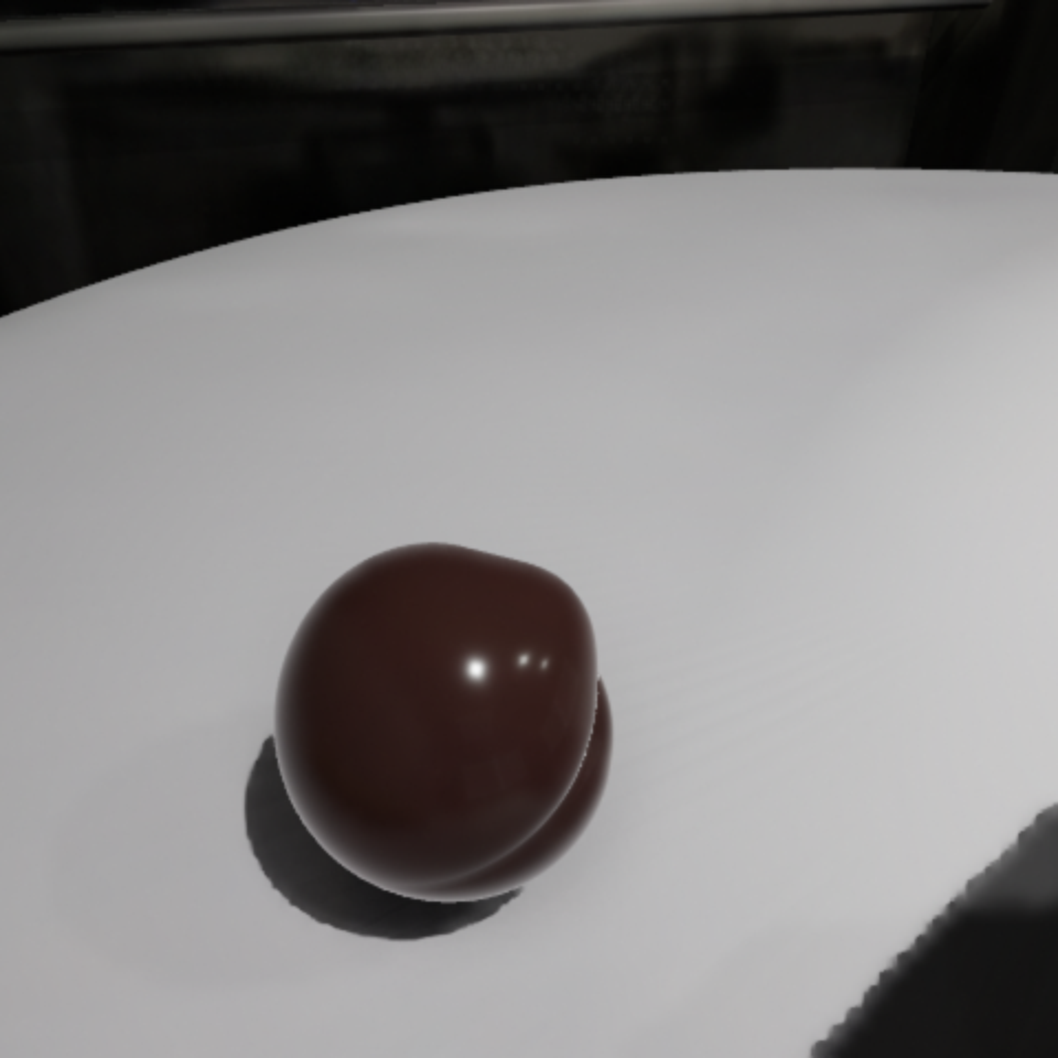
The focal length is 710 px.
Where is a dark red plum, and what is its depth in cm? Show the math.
Position in the image: (505, 746)
Endpoints: (444, 542), (444, 901)
Size in pixels = 901 - 542 = 359 px
Real size: about 4.7 cm
Depth = focal length * real size / size in pixels = 710 * 4.7 / 359 = 9.3 cm
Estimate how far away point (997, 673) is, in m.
0.147
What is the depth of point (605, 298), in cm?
34.6
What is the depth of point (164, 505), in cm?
20.7
